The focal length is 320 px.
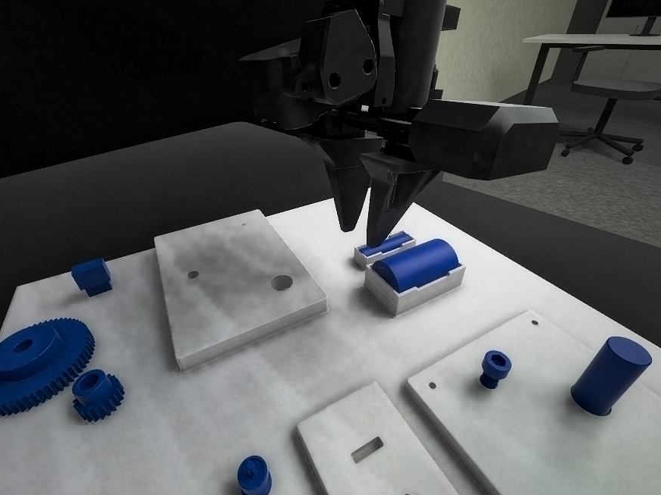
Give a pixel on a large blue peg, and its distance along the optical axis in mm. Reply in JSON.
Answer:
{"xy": [602, 383], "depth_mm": 165}

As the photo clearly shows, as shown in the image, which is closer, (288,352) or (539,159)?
(539,159)

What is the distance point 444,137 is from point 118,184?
1.517 ft

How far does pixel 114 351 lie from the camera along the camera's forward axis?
211 millimetres

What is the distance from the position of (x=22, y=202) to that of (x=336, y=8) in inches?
18.56

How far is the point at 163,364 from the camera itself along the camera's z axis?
0.203 metres

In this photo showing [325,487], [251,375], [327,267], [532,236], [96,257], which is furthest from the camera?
[532,236]

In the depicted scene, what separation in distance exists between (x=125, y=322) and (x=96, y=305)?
36 mm

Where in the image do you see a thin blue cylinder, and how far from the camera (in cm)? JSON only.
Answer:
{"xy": [387, 242], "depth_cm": 28.5}

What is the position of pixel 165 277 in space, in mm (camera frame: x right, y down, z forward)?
(-131, 23, 250)

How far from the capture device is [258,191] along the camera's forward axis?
0.414 meters

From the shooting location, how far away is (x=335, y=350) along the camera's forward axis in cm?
21.3

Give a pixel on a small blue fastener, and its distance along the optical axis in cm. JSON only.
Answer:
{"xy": [498, 367], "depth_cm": 17.4}

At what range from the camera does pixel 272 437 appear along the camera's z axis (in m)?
0.171

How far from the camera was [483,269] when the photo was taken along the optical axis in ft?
0.913

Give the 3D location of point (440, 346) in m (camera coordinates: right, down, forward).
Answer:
(0.071, 0.064, 0.216)

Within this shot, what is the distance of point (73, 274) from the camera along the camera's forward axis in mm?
233

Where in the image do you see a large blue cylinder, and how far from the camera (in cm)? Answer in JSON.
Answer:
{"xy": [433, 259], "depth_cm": 24.1}

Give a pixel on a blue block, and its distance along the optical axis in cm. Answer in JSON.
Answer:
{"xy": [91, 277], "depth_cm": 24.1}

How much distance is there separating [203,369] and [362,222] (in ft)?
0.675

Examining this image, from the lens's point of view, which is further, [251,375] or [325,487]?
[251,375]

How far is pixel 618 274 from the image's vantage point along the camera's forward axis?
11.16 inches
